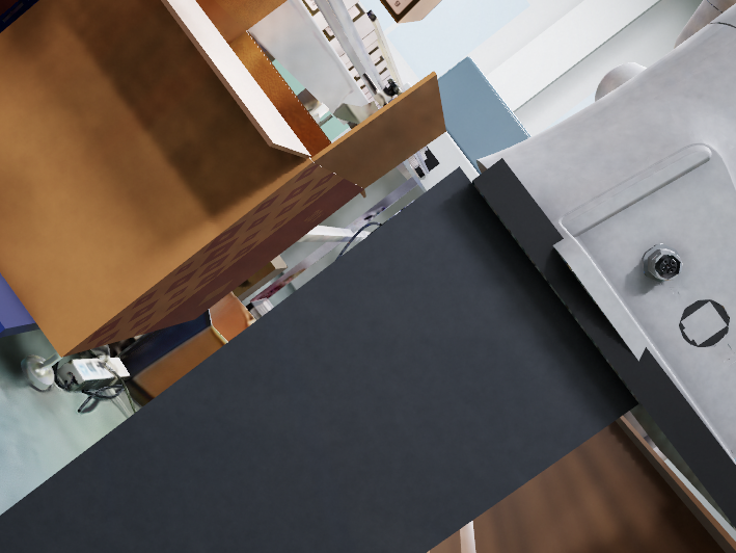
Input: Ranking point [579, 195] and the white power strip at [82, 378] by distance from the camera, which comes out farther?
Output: The white power strip at [82, 378]
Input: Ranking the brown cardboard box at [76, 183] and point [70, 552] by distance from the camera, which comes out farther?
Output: The brown cardboard box at [76, 183]
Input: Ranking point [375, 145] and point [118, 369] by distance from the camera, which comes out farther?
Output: Point [118, 369]
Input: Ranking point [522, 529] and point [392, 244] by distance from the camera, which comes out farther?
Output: Point [522, 529]
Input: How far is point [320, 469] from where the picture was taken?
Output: 42.0 centimeters
